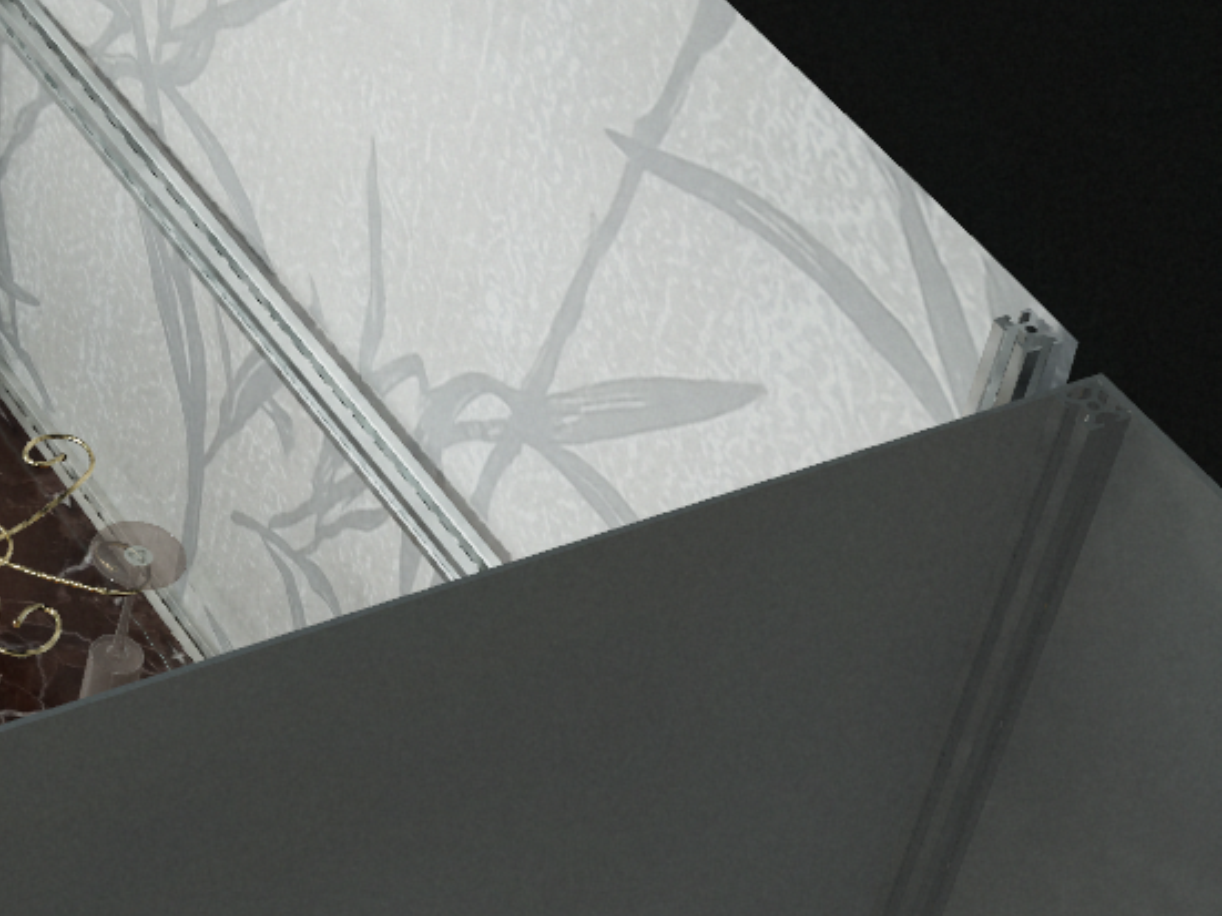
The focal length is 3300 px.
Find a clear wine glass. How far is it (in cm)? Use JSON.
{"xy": [118, 546], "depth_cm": 239.7}
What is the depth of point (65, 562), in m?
2.860
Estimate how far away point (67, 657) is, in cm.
277.6
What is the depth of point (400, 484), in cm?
239.3
